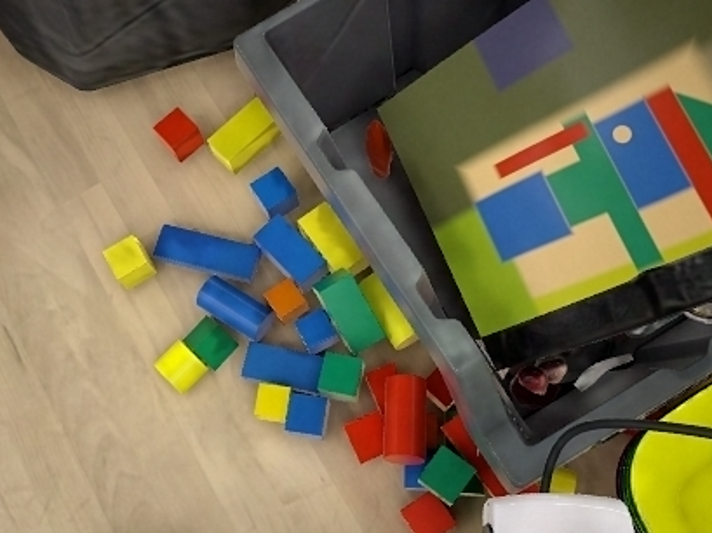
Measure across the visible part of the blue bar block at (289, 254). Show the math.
Real span ≈ 3.4 cm
Edges: (277, 267), (306, 238)
Apparent span = √((306 - 277)² + (267 - 238)²) = 41 px
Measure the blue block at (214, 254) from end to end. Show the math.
Real span ≈ 9.1 cm
Edges: (156, 240), (257, 265)
Apparent span = √((257 - 156)² + (265 - 240)²) = 104 px
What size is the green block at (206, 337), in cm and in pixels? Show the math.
Real span ≈ 3.8 cm
Edges: (195, 326), (227, 358)
Apparent span = √((227 - 195)² + (358 - 326)²) = 45 px
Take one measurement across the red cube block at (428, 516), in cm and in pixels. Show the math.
Real span ≈ 3.0 cm
Edges: (411, 529), (445, 506)
Apparent span = √((445 - 411)² + (529 - 506)²) = 41 px
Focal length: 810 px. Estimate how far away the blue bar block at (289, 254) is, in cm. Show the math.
Distance = focal length × real span / apparent span = 810 × 3.4 / 41 = 67.2 cm
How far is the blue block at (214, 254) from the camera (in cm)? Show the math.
Distance = focal length × real span / apparent span = 810 × 9.1 / 104 = 70.9 cm
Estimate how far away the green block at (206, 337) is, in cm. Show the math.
Distance = focal length × real span / apparent span = 810 × 3.8 / 45 = 68.4 cm
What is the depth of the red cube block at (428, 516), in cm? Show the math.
Distance = focal length × real span / apparent span = 810 × 3.0 / 41 = 59.3 cm
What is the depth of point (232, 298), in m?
0.650
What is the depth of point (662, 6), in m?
0.434
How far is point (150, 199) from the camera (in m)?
0.719
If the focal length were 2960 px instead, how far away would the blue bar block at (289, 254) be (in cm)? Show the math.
Distance = focal length × real span / apparent span = 2960 × 3.4 / 41 = 245.5 cm
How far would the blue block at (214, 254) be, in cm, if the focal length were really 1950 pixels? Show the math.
Distance = focal length × real span / apparent span = 1950 × 9.1 / 104 = 170.6 cm
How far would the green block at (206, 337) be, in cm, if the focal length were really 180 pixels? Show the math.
Distance = focal length × real span / apparent span = 180 × 3.8 / 45 = 15.2 cm
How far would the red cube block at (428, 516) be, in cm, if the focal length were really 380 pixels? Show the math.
Distance = focal length × real span / apparent span = 380 × 3.0 / 41 = 27.8 cm
